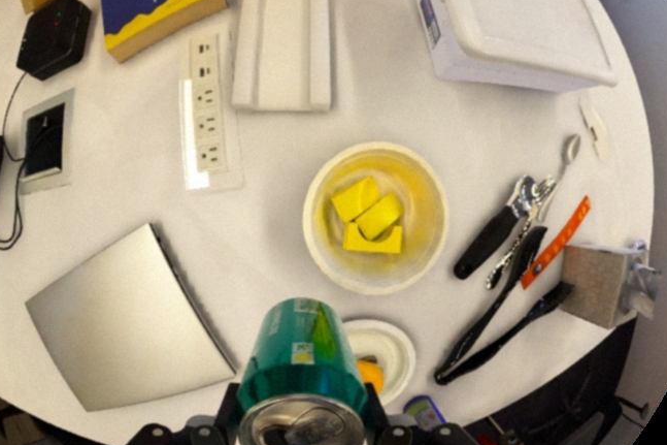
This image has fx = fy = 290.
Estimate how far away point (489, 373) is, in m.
0.32
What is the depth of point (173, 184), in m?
0.34
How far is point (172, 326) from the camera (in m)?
0.31
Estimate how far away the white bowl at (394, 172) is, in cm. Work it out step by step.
Physical span ≈ 15.4 cm
Edge pixels: (376, 141), (376, 295)
Span in the image = 295 − 141 = 154 px
Distance = focal length × physical span ÷ span in the image = 290 × 15.4 ÷ 154 = 29.0 cm
